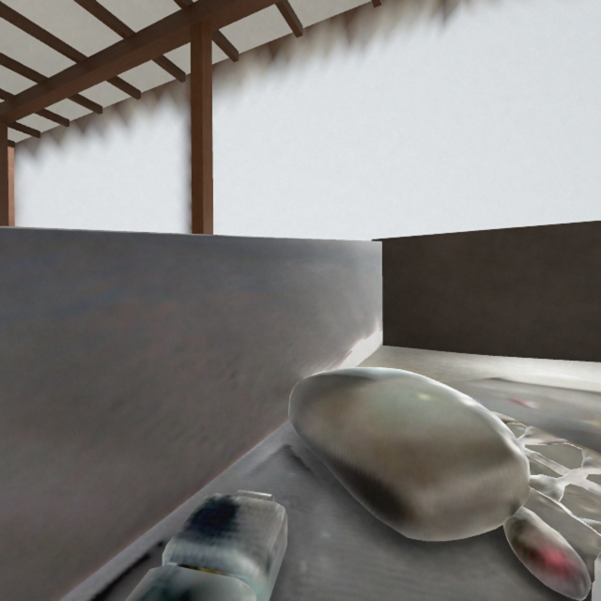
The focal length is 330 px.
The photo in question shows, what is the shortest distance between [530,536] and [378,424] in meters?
0.032

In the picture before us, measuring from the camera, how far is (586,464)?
7.2 centimetres

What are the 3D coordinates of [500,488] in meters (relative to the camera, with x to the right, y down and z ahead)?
(0.039, 0.036, 0.065)

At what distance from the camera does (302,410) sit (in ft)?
0.325

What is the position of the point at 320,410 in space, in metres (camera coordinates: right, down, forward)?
(0.005, 0.030, 0.091)

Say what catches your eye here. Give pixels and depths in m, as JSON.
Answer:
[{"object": "smooth stone", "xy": [429, 462], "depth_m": 0.063}]

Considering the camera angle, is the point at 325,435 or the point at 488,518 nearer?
the point at 488,518

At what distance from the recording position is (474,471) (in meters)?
0.064

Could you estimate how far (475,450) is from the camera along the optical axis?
0.067 meters

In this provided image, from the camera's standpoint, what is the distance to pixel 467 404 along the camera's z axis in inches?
3.23

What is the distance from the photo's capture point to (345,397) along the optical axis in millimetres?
87

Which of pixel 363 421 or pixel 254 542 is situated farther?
pixel 363 421

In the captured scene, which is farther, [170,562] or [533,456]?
[533,456]

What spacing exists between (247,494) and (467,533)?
4.3cm

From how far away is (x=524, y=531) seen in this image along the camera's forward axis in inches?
2.47

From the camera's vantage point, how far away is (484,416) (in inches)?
3.06

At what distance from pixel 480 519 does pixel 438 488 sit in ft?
0.034
